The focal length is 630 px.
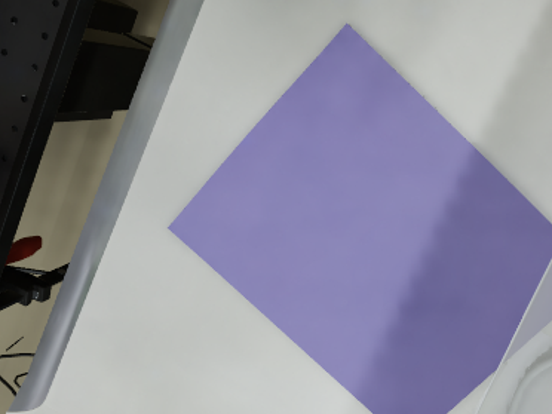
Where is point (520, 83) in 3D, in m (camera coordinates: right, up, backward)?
(0.215, 0.108, -0.528)

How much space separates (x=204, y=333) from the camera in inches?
25.72

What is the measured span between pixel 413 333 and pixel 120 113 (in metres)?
1.001

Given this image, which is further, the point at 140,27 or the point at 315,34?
the point at 140,27

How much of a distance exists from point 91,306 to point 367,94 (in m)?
0.357

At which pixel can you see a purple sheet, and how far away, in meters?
(417, 293), 0.582 meters

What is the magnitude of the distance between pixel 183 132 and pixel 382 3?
0.219 meters

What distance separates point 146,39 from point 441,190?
1.791 ft

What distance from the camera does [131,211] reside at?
65.1 cm

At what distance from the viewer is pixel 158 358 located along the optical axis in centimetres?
67.3

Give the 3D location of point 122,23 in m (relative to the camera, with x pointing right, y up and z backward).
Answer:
(-0.284, 0.356, -1.339)

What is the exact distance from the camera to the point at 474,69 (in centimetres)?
53.7

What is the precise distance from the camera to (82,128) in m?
1.459

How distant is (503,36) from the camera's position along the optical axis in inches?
20.70

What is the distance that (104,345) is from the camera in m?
0.687

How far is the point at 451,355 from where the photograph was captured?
1.911 ft

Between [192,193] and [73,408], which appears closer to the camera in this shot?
[192,193]

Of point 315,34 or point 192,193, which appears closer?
point 315,34
